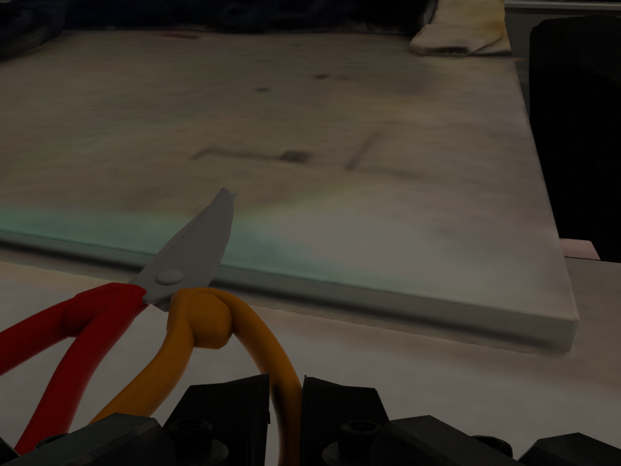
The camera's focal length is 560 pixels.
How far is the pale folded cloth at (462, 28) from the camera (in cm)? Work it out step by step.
Physical span: about 16.3 cm
Opposite edges: (421, 28), (504, 28)
Apparent span = 504 - 421 = 83 px
Distance = focal length * physical span / apparent span = 560 * 16.3 / 83 = 110.0 cm
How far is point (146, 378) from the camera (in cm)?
13.0
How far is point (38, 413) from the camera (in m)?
0.119
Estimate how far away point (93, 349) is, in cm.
14.3
